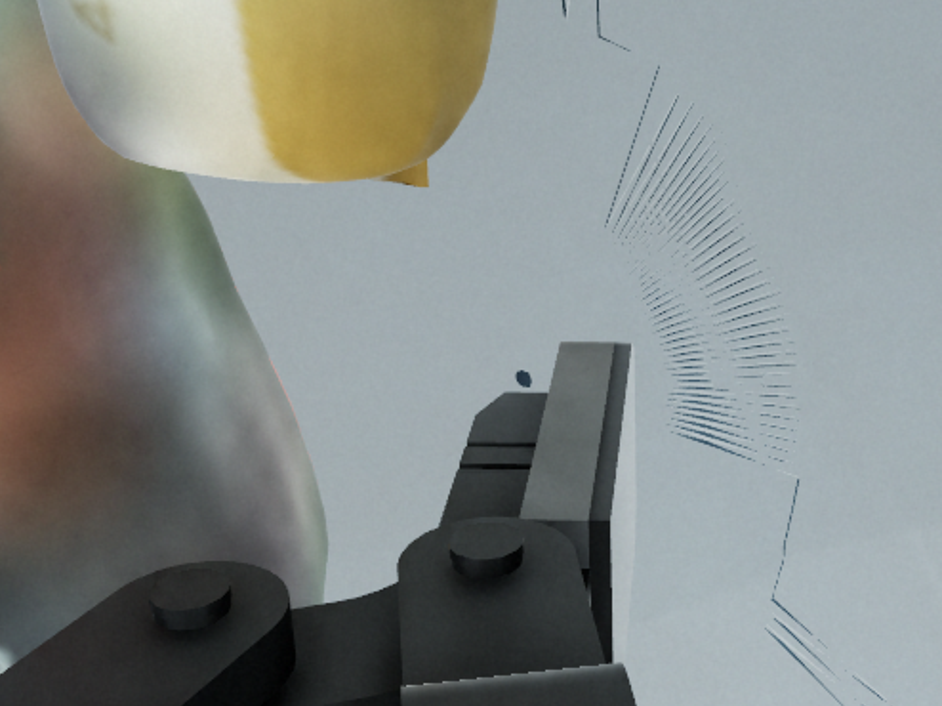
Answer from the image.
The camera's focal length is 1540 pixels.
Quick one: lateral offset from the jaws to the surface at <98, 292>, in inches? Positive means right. -2.6
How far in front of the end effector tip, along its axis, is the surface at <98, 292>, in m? 0.009
